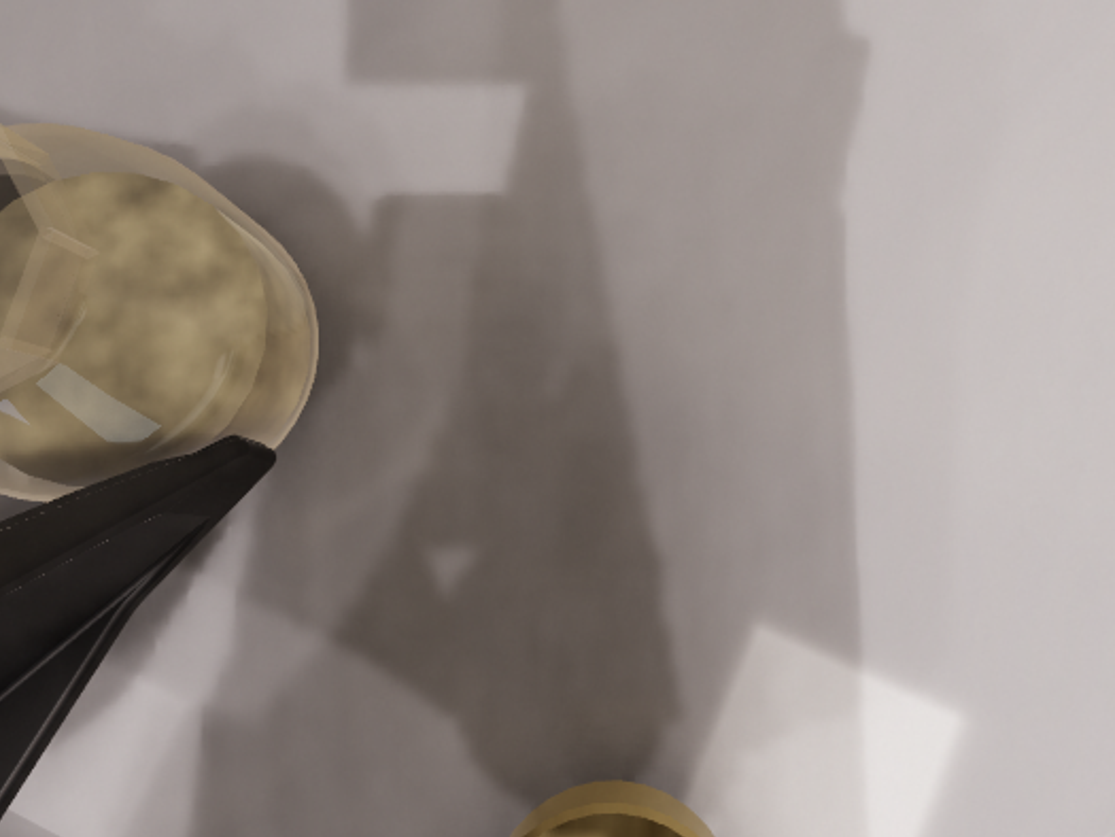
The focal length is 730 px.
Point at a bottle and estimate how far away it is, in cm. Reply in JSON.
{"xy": [71, 294], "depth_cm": 7.4}
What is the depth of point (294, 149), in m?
0.145
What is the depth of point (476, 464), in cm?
13.6
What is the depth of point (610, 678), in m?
0.131
